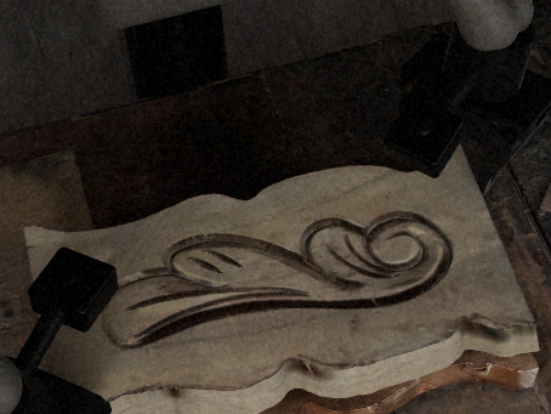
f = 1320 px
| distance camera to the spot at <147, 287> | 37.0 in. |
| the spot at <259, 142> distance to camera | 44.0 in. |
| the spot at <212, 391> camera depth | 34.9 in. |
